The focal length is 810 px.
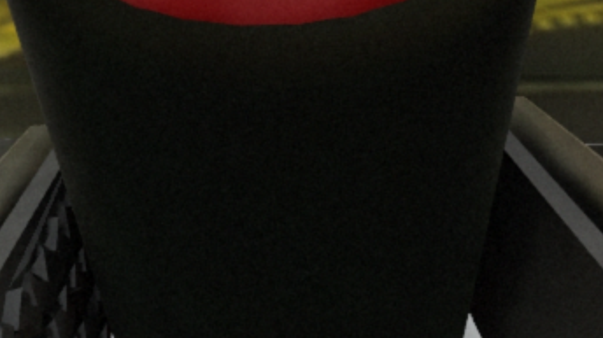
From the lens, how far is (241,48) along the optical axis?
0.146 ft

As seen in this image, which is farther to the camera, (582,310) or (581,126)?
(581,126)

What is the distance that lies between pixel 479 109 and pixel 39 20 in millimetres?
28

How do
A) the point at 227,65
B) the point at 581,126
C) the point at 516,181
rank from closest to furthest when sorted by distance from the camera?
the point at 227,65 → the point at 516,181 → the point at 581,126

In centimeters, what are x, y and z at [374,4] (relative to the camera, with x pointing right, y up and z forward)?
(0.4, 0.9, 4.5)

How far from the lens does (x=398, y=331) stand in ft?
0.225

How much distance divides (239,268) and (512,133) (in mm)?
36

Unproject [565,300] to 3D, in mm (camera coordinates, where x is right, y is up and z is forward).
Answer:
(20, -10, 63)

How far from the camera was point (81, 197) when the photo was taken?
62mm

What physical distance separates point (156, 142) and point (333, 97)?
0.012m

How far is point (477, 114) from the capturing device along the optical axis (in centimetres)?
5.4

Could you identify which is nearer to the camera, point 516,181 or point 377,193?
point 377,193

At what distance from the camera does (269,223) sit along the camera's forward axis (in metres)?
0.053

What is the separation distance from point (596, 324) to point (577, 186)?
0.53 inches

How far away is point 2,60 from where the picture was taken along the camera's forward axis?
11.9 centimetres

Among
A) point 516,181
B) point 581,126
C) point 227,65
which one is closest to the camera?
point 227,65

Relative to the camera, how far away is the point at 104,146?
53 millimetres

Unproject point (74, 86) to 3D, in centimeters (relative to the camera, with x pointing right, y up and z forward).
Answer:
(-1.4, 0.5, 5.0)

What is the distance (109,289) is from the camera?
72 mm

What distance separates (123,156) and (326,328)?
0.88 inches

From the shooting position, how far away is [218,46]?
45mm
